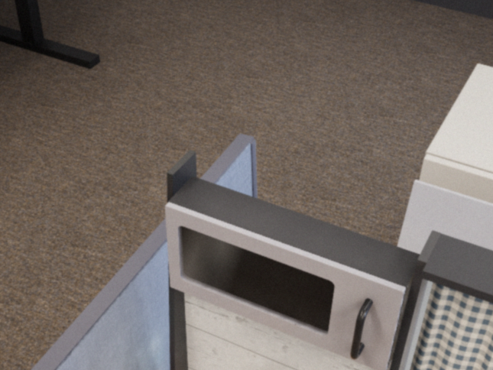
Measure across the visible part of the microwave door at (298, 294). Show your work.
Physical size ≈ 31.7 cm
Edges: (167, 247), (395, 330)
Apparent size = sqrt((395 - 167)^2 + (330 - 247)^2) = 243 px
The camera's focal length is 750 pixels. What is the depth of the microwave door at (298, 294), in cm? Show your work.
Distance = focal length * physical size / apparent size = 750 * 31.7 / 243 = 97.8 cm
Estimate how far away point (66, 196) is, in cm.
253.5
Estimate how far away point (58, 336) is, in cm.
208.0
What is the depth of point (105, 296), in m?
1.16
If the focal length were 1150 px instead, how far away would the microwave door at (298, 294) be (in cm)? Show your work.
Distance = focal length * physical size / apparent size = 1150 * 31.7 / 243 = 150.0 cm
